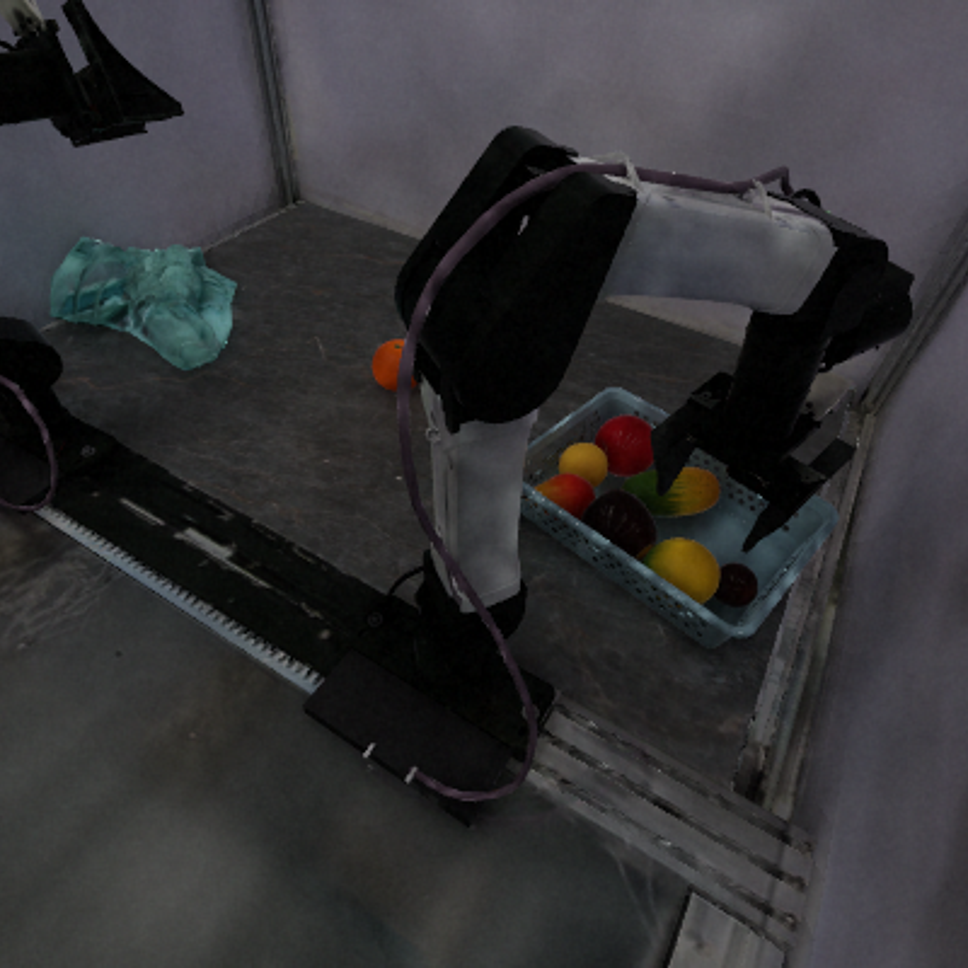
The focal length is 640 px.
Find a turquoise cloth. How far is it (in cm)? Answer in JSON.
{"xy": [146, 306], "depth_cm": 99.5}
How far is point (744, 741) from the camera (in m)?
0.604
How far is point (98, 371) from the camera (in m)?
0.945
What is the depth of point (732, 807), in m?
0.567
